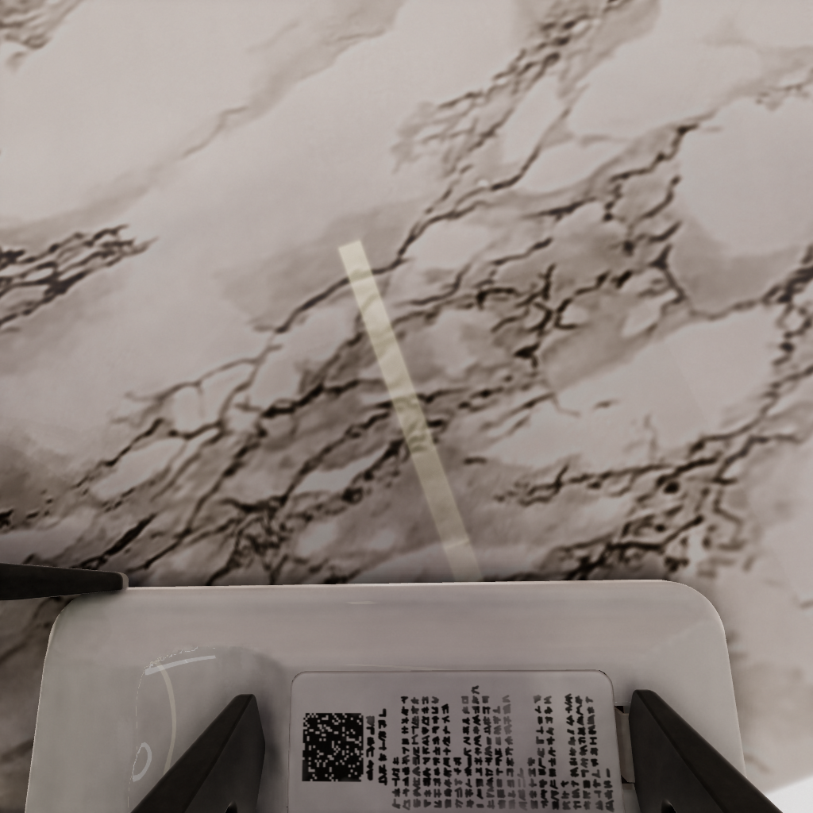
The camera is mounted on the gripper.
Q: to point at point (x=519, y=88) how must the gripper move in left right and up down
Measure in millimetres. Use signs: + is left and down.
A: [-24, -107]
Q: do i go right to grab point (x=805, y=737)? (yes/no)
A: Yes.
Q: Can you confirm the jaws are lined up with point (x=780, y=622) to within 30 mm? (yes/no)
A: No.
Q: How much should the hand move up or down, in its own frame, to line up with point (x=805, y=737)? Measure in millimetres. Count down as positive.
A: 20
